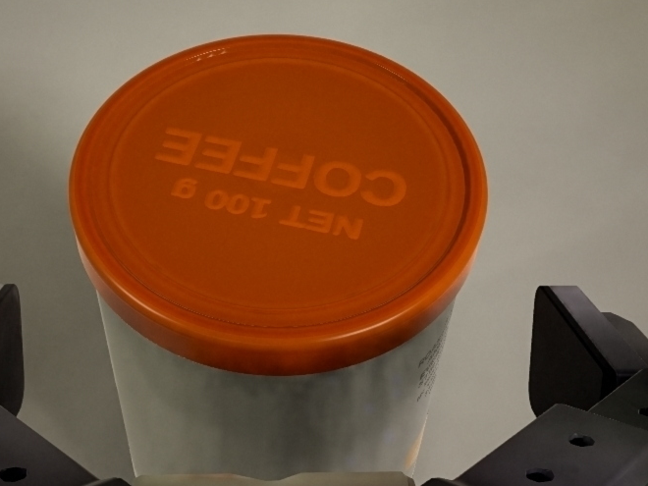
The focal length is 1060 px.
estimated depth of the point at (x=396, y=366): 189 millimetres
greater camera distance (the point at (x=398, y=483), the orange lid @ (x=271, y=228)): the orange lid @ (x=271, y=228)
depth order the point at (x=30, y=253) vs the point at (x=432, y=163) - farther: the point at (x=30, y=253)
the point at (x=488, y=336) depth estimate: 330 millimetres
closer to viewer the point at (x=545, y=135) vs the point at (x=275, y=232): the point at (x=275, y=232)
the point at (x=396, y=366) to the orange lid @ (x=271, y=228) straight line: 34 millimetres
